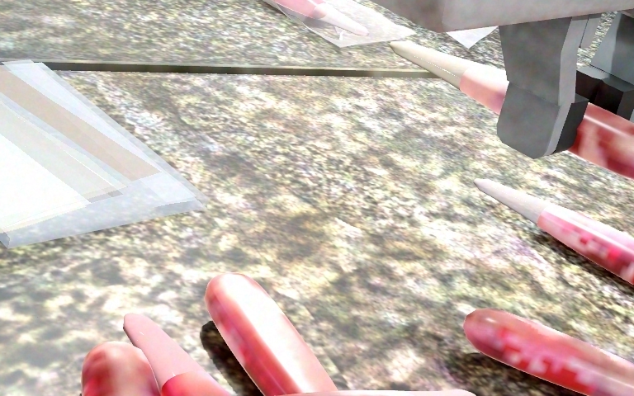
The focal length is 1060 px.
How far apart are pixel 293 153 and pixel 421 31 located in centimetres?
21.0

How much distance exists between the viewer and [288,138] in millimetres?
443

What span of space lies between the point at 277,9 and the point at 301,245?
0.25 m

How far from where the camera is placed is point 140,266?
33.2cm

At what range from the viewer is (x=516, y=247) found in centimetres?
40.3

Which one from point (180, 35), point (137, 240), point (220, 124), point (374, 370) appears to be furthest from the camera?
point (180, 35)

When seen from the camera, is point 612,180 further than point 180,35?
No

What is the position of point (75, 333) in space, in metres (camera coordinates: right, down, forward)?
(-0.067, 0.038, 0.295)

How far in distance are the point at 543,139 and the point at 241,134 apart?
17.2cm

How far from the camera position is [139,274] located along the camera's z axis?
1.076 feet

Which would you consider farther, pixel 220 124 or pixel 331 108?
pixel 331 108

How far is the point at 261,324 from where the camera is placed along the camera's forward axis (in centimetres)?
29.2

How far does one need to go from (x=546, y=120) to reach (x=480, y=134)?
0.682 feet

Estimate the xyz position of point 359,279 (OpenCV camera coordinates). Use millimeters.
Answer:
(14, 27, 356)

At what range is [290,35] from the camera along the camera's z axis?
55.5cm

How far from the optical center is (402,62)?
21.97 inches

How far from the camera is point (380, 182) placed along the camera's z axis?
0.42 m
